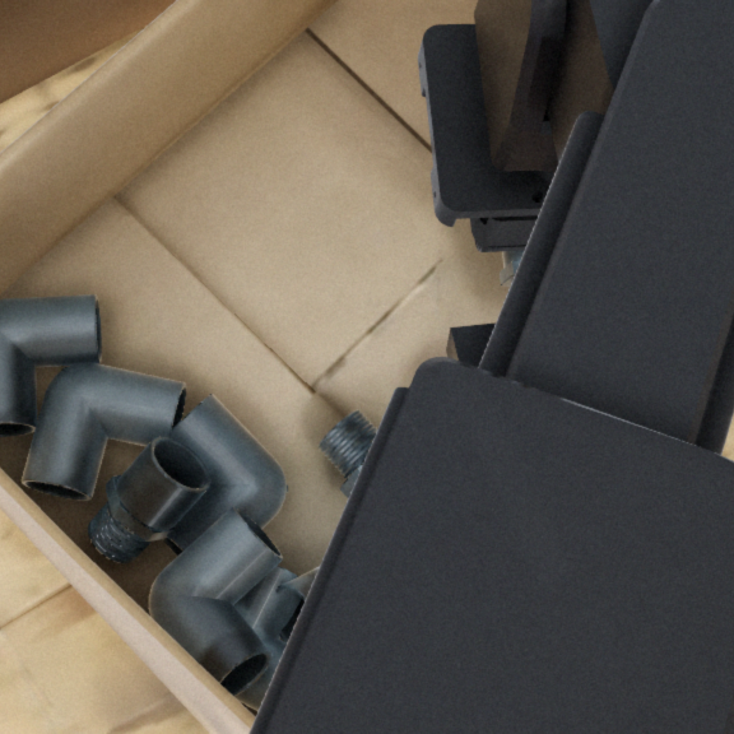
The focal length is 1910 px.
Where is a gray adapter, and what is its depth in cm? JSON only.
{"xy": [170, 477], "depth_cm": 64.8}
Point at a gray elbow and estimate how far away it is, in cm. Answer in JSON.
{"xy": [60, 444], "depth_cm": 66.3}
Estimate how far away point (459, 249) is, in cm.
73.5
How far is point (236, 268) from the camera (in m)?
0.718
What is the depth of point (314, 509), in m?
0.698
